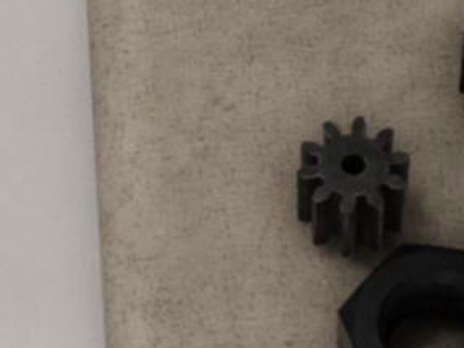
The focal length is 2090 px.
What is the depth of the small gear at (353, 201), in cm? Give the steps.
Real size ~ 3.5 cm
Endpoints: (353, 121), (353, 249)
Size in the image = 249 - 121 = 128 px
Depth = focal length * real size / size in the image = 2090 * 3.5 / 128 = 57.1 cm
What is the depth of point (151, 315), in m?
0.563
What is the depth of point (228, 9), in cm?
60.8
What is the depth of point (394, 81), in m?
0.596
